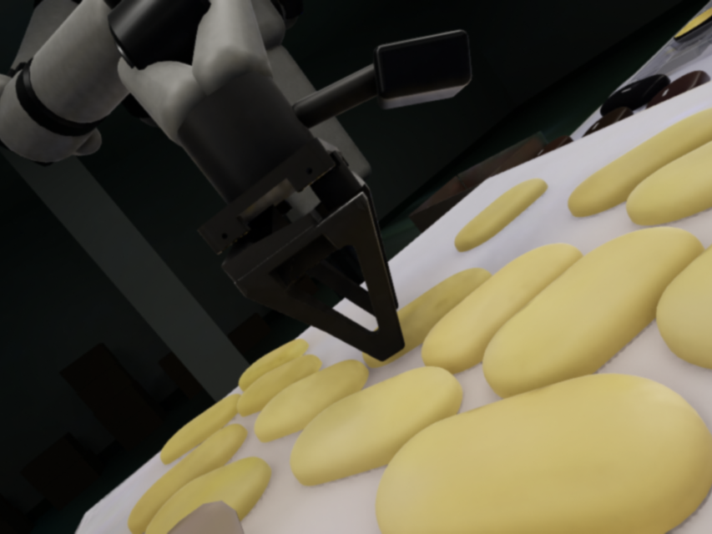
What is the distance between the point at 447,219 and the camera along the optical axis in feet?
1.461

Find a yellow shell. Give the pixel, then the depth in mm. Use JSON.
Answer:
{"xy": [654, 197], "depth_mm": 165}

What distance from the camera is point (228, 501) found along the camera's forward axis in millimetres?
178

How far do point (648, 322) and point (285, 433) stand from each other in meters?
0.171

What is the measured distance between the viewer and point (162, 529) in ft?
0.635

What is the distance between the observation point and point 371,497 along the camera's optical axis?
0.135m

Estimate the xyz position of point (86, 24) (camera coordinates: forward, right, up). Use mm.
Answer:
(273, -174, 157)

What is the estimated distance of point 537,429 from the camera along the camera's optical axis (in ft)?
0.324

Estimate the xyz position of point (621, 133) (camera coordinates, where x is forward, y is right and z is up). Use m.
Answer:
(0.303, 0.186, 0.093)

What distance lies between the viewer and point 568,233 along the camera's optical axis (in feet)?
0.704

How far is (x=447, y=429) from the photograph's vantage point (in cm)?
12.1

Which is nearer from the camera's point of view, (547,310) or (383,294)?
(547,310)

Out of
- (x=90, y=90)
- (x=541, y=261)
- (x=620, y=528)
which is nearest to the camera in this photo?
(x=620, y=528)

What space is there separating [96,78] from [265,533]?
31.3 centimetres

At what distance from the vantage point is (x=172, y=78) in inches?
7.86

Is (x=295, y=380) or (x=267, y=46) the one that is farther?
(x=267, y=46)

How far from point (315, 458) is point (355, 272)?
70.6 cm
